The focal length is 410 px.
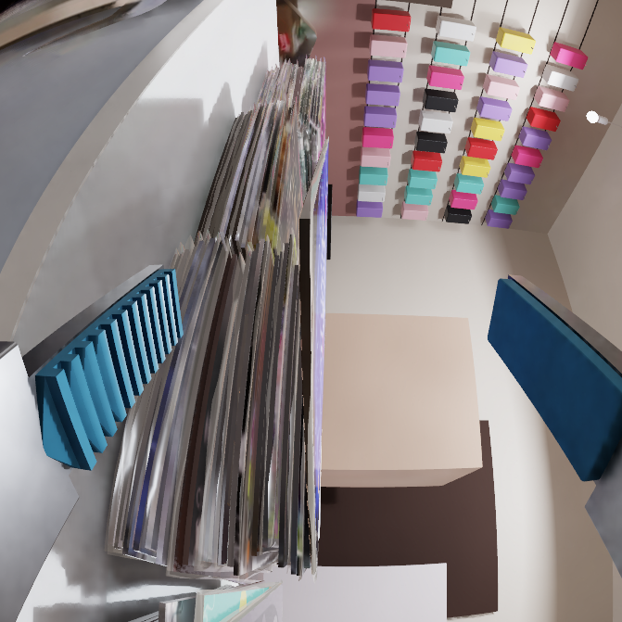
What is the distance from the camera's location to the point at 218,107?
0.37 metres

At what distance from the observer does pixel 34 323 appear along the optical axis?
138 millimetres

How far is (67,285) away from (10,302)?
0.03 m

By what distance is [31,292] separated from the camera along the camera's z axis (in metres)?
0.14

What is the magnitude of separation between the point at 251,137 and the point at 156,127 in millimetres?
148

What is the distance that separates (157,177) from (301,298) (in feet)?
0.62

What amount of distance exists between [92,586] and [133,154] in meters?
0.24

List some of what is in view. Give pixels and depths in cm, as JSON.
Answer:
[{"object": "blue jellyfish plaque", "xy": [311, 399], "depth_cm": 13.1}]

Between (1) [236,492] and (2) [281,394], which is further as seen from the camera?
(2) [281,394]

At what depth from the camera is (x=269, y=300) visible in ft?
0.91

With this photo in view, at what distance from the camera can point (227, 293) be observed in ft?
0.86

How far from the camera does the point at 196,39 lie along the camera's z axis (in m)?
0.29

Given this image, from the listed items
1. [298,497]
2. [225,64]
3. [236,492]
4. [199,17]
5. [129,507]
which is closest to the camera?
[129,507]

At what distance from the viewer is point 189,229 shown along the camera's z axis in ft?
1.06

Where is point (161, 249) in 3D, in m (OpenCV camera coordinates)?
(-0.104, -0.044, 0.269)

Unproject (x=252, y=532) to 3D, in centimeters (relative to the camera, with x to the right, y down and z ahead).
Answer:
(-3.4, 12.1, 19.8)

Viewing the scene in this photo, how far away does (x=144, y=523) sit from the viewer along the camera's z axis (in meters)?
0.15

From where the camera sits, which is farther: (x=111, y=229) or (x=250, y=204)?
(x=250, y=204)
